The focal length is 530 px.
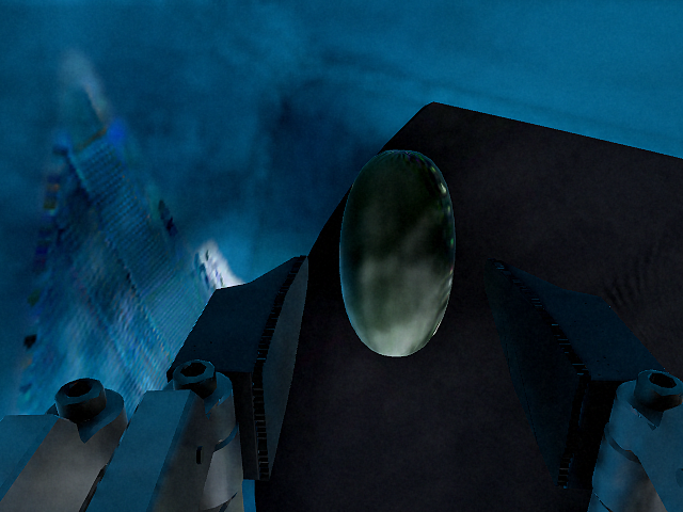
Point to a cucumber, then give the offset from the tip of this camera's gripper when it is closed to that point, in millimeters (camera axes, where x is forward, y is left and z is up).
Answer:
(385, 275), offset (-7, 3, -2)

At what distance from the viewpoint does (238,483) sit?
0.240 feet

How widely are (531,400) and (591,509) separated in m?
0.021

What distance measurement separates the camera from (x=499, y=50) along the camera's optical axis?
0.116 meters

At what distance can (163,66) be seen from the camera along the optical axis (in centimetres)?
10.6

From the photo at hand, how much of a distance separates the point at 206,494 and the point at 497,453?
0.107 meters

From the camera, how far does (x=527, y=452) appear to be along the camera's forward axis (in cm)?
15.1

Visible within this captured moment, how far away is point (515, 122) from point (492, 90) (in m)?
0.013

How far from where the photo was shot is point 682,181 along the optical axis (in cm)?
14.1

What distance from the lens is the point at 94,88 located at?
0.089m

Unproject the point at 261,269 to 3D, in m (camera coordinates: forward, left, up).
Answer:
(0.159, 0.024, -0.004)

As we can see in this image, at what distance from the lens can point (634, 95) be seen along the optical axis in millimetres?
119

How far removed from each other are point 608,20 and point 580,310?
5.2 cm

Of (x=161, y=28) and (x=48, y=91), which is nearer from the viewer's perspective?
(x=48, y=91)

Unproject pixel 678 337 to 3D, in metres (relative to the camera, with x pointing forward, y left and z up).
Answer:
(0.143, -0.092, -0.022)

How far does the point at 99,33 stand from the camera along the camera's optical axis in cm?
8.8

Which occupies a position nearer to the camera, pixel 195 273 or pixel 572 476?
pixel 572 476
